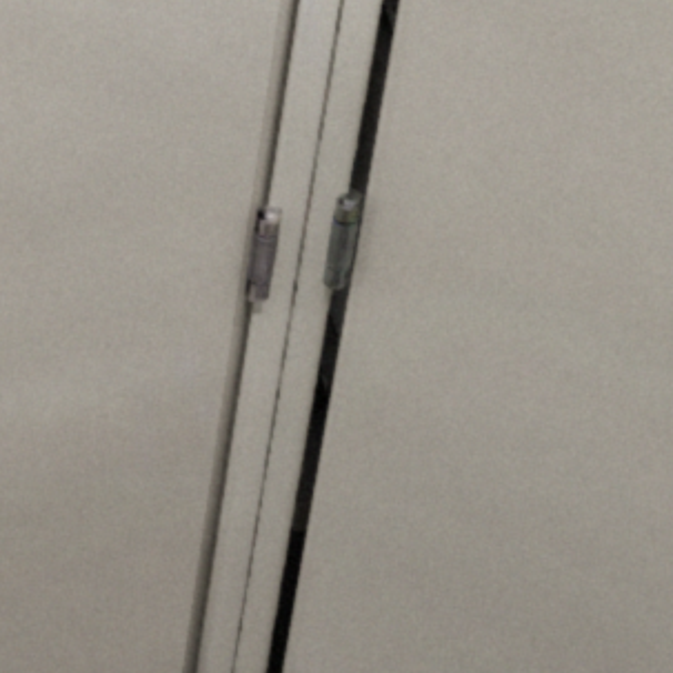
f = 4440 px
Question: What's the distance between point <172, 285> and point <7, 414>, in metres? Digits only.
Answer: 0.11

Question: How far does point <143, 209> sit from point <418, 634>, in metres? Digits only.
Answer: 0.37

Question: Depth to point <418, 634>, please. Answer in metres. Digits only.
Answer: 2.44

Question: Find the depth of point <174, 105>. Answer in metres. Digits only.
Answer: 2.12

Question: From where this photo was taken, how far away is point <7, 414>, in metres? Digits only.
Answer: 2.27

